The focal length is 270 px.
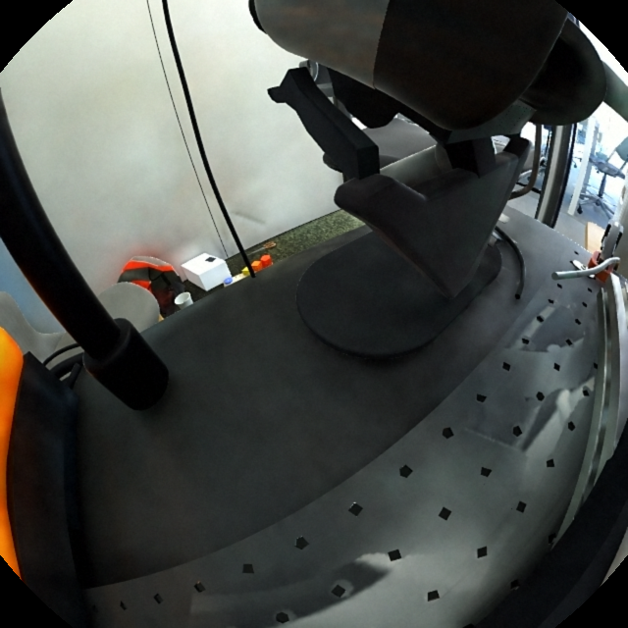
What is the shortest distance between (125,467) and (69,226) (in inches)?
62.59

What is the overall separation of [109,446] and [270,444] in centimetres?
10.9

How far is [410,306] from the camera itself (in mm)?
161

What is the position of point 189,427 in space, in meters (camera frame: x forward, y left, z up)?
(0.131, 0.069, -0.063)

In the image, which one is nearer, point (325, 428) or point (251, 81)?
point (325, 428)

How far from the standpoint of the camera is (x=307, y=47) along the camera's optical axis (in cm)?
6.3

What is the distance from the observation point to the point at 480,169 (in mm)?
99

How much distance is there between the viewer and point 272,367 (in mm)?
153

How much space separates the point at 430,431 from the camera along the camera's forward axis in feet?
0.338

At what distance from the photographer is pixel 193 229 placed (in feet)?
4.771

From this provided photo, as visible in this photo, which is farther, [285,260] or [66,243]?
[66,243]

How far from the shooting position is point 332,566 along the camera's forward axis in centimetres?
7.1

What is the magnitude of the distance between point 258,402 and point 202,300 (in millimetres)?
105

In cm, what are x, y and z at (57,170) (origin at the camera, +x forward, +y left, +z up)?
(79.3, 129.0, 72.3)

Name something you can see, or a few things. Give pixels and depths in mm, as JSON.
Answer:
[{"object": "black stand", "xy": [432, 238], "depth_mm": 102}, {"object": "white carton", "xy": [203, 274], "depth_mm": 1419}]

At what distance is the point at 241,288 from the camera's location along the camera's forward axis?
0.206 metres

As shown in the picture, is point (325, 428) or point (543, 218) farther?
point (543, 218)

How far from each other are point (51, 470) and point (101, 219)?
5.037 ft
